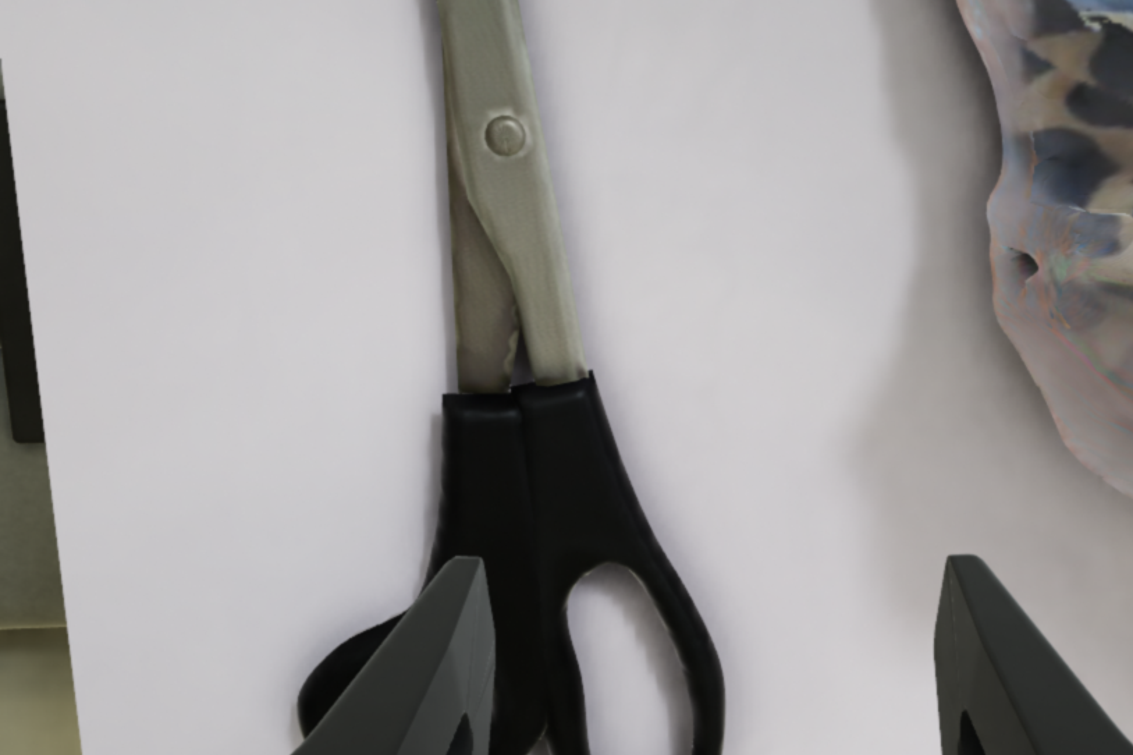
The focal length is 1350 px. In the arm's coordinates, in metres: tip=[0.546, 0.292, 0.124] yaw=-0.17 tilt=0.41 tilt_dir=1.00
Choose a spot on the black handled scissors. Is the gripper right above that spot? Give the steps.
Black handled scissors: pixel (543, 528)
Going straight down, the gripper lands at: (622, 344)
Offset right in the image ≈ -0.015 m
Offset up in the image ≈ -0.027 m
Image right, in the arm's axes = (cos(yaw), sin(yaw)) = (cos(-0.17), sin(-0.17)) = (0.986, -0.169)
Image up, in the arm's axes = (-sin(yaw), cos(yaw)) = (0.169, 0.986)
Move = offset right × image right + offset up × image up = -0.015 × (0.986, -0.169) + (-0.027) × (0.169, 0.986) = (-0.019, -0.024) m
New position = tip + move = (0.546, 0.292) + (-0.019, -0.024) = (0.527, 0.268) m
Distance to move = √((-0.019)² + (-0.024)²) = 0.031 m
Lined up (within 0.02 m)? 0.031 ≥ 0.02, so no
